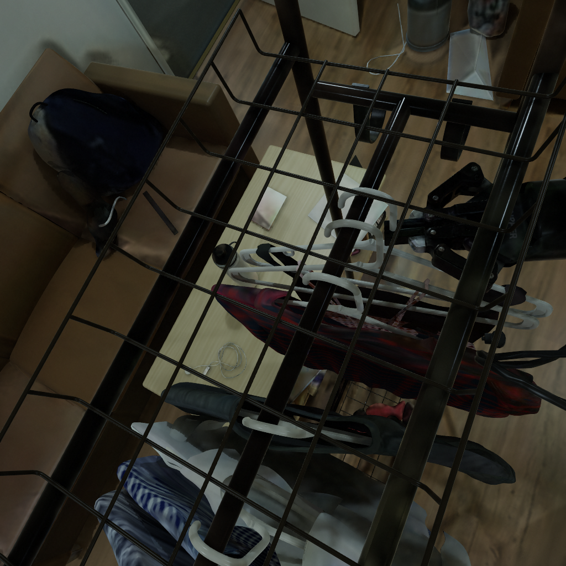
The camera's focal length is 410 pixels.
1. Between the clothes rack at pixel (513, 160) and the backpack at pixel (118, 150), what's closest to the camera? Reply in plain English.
The clothes rack is in front.
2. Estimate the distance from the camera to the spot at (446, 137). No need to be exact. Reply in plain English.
Around 0.4 meters.
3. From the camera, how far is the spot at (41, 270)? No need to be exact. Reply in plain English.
Maybe 1.7 meters.
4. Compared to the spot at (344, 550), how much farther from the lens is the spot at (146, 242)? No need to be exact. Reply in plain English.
Just about 1.3 meters.
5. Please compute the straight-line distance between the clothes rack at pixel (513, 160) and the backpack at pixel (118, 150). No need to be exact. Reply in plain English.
Roughly 1.6 meters.
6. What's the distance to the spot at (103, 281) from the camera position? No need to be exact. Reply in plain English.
It's 1.7 meters away.
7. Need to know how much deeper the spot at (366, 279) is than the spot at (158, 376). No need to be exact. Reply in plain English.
Roughly 0.4 meters farther from the camera.
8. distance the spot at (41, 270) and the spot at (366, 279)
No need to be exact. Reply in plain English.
~1.4 meters
